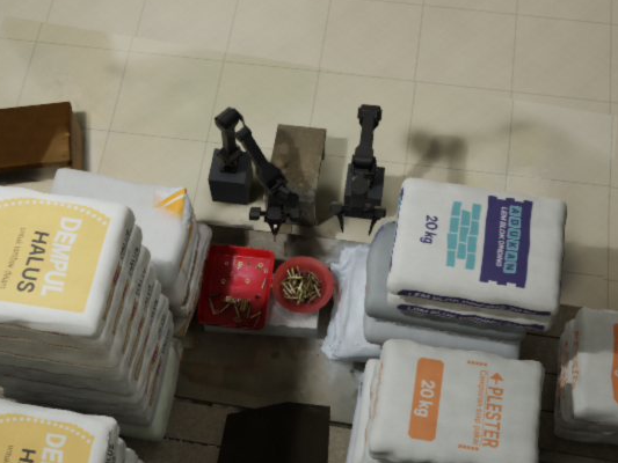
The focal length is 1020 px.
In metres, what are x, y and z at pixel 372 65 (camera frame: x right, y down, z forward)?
(0.269, -0.702, 4.314)

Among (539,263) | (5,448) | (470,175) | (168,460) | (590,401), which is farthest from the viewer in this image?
(470,175)

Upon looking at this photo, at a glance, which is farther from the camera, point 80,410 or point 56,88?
point 56,88

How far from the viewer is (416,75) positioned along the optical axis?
168.76 inches

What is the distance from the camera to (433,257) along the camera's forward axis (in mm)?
2987

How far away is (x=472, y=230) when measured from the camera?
3.023 meters

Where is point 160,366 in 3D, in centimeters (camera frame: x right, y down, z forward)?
(-48.3, 44.0, 333.3)

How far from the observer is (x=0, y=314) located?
2.567 m

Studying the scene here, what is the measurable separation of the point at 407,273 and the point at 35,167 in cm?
165.4

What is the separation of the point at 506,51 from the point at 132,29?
1604 millimetres

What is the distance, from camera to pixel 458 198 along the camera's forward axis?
120.97 inches

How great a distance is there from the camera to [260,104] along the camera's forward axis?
13.895ft

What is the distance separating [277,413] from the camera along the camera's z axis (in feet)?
11.691

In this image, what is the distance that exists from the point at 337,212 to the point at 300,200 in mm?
421

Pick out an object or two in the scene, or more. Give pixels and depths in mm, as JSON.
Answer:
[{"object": "red tray", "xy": [231, 252], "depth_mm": 3721}, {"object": "red plate", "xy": [320, 270], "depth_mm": 3668}]

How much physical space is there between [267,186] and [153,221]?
0.457m

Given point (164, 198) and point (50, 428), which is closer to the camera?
point (50, 428)

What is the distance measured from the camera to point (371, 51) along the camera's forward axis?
434.6 centimetres
